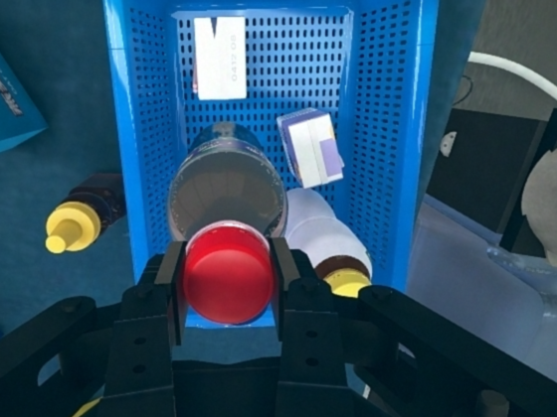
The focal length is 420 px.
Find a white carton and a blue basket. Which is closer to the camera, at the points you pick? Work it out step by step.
White carton: pixel (218, 50), depth ≈ 33.8 cm
Blue basket: pixel (399, 211), depth ≈ 39.1 cm
Depths: 33.8 < 39.1
Closer: white carton
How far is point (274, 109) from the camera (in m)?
0.458
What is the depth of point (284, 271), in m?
0.129
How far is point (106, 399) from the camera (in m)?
0.068
